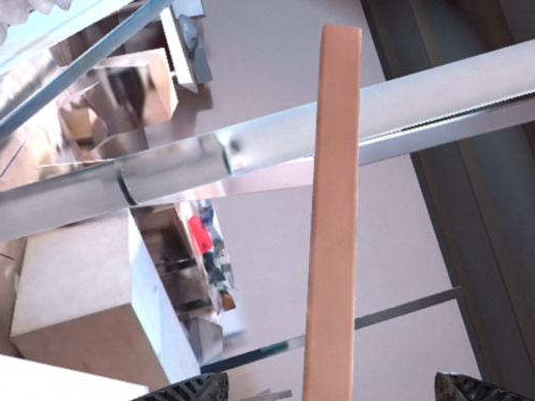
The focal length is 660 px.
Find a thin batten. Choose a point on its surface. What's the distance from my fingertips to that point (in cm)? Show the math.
Where the fingertips would meet: pixel (331, 383), depth ≈ 15.7 cm
Thin batten: pixel (329, 258), depth ≈ 18.3 cm
Ahead = object depth - fingertip depth = 18.3 - 15.7 = 2.6 cm
Right of the fingertips ≈ 0.0 cm
Down from the fingertips ≈ -3.0 cm
Total distance = √(ahead² + right² + down²) = √(2.6² + 0.0² + (-3.0)²) = 4.0 cm
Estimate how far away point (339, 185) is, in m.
0.19
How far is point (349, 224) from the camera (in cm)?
18.7
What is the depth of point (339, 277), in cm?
18.2
